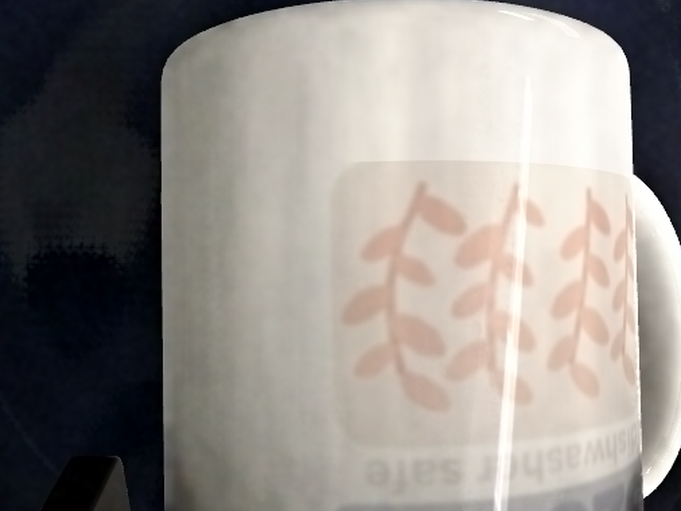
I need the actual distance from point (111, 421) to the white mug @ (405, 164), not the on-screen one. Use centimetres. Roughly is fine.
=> About 11 cm apart.
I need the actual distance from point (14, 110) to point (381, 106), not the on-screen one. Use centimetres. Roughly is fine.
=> About 11 cm apart.
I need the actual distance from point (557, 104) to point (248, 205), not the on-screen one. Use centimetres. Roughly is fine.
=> About 4 cm apart.
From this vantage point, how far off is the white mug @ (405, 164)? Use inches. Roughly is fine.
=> 4 in or so.
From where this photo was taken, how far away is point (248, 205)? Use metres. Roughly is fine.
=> The camera is 0.10 m from point (248, 205).
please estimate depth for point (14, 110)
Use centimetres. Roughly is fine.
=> Close to 17 cm.
